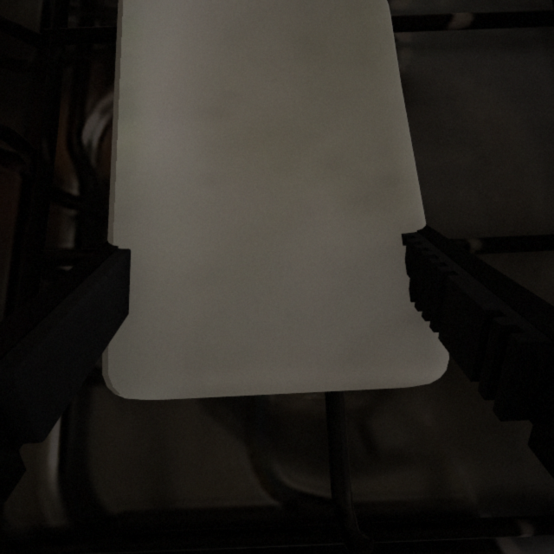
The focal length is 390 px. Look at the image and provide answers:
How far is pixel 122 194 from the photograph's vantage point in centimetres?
8.7

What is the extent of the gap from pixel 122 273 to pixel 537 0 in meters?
0.25

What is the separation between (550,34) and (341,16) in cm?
16.0

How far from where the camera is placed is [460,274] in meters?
0.07

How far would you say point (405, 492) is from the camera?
15.3cm

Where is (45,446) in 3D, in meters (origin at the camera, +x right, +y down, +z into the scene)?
(-0.088, 0.064, 0.149)

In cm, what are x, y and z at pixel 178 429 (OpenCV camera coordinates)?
(-4.0, 6.2, 15.9)

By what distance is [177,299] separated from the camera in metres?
0.08

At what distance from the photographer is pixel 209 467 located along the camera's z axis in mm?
155

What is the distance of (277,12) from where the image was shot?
0.328 ft

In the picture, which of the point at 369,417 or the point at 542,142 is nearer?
the point at 369,417

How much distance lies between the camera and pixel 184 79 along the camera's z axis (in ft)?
0.31

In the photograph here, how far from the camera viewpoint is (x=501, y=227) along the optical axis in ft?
0.58

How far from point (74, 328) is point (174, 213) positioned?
0.117 ft

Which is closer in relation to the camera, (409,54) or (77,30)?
(77,30)

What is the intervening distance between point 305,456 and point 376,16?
0.492 feet

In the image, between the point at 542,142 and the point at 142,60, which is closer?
the point at 142,60
